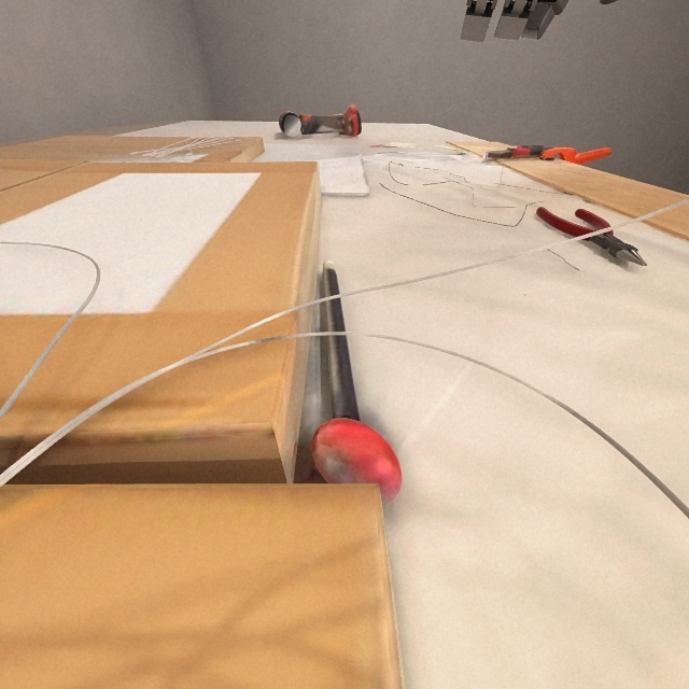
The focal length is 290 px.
The red-tipped black rod seen at (356, 445) sits 87mm from the camera.
Taking depth into account, the red handled pliers seen at (627, 252) and the red-tipped black rod seen at (356, 445) are 272mm apart.
Given the long wooden board seen at (634, 194) and the red handled pliers seen at (627, 252), the farther one from the lens is the long wooden board.
For point (146, 323) versus point (236, 490), closer to the camera is point (236, 490).
A straight line from point (3, 430) to the long wooden board seen at (634, 194) would be 599mm long.
From the lens, point (6, 152) is about 447mm away.
Between point (97, 190) and point (169, 297), the more distant from the lens is point (97, 190).
Seen from the camera, point (3, 430) lies at a depth of 65mm.
